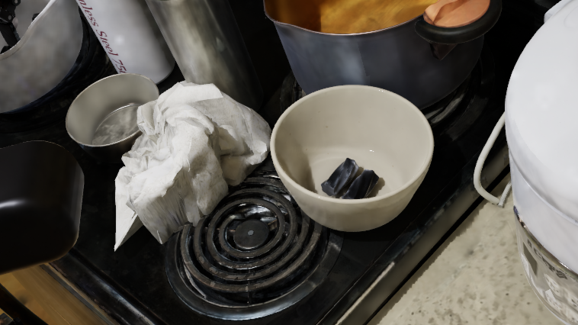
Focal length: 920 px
Question: Looking at the crumpled white cloth, how wide is it (cm)? Reply in plain English.
Answer: Edge to edge, the crumpled white cloth spans about 17.5 centimeters.

Question: What's the camera's distance to the crumpled white cloth (cm)? Reply in plain English.
Answer: From where the picture was taken, the crumpled white cloth is about 88.9 centimeters away.

